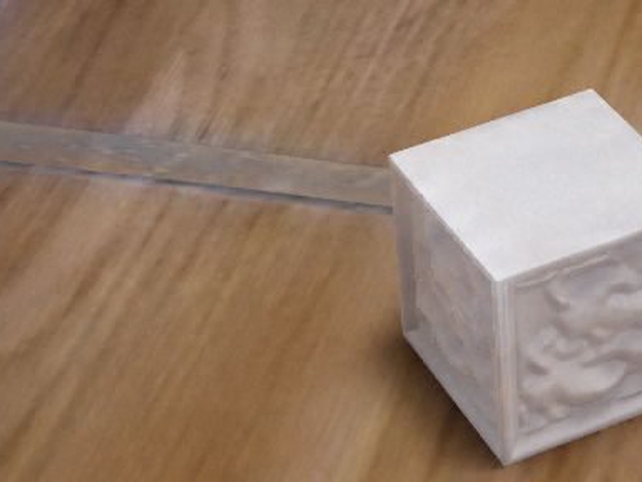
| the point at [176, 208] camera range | 572 mm |
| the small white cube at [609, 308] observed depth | 472 mm |
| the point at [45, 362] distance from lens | 527 mm |
